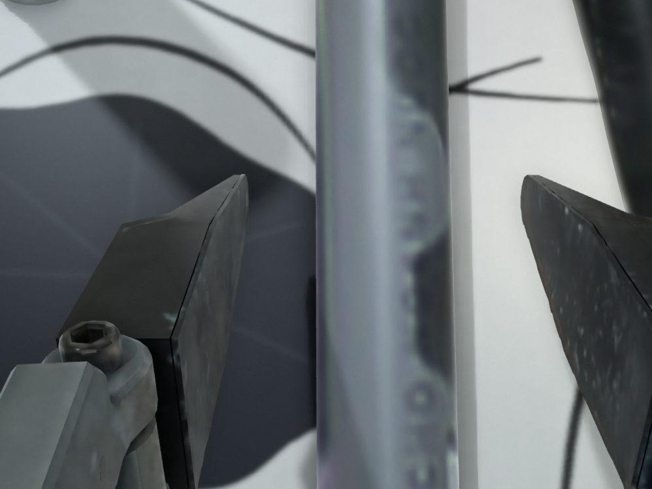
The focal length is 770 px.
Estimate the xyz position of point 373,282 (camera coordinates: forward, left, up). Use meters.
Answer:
(0.132, -0.008, -0.007)

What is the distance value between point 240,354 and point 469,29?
0.08 metres

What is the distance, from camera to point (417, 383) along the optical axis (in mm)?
131

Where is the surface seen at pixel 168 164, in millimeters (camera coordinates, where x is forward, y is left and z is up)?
(162, 33, 17)

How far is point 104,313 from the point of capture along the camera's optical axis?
79 mm

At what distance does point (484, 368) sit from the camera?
155mm

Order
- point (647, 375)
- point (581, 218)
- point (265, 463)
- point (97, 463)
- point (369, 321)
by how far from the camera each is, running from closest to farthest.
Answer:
point (97, 463) < point (647, 375) < point (581, 218) < point (369, 321) < point (265, 463)

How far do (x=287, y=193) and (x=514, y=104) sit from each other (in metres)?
0.05

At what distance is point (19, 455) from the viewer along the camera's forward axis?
0.159ft

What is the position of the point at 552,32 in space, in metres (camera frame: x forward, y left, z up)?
(0.165, -0.049, 0.046)

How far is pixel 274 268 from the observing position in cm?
15.9

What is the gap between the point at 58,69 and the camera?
0.544ft

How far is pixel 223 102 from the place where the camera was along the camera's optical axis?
0.16 metres

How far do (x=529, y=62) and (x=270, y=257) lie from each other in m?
0.07

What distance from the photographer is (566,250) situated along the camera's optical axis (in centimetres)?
10.5

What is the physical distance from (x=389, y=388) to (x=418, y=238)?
0.03m

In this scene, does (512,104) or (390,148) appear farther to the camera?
(512,104)

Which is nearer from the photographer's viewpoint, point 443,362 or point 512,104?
point 443,362

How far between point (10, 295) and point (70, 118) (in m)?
0.04

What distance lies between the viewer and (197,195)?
16.1 cm

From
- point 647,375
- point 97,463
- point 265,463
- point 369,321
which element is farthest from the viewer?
point 265,463

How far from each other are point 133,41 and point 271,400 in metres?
0.08

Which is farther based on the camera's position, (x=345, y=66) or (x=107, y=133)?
(x=107, y=133)
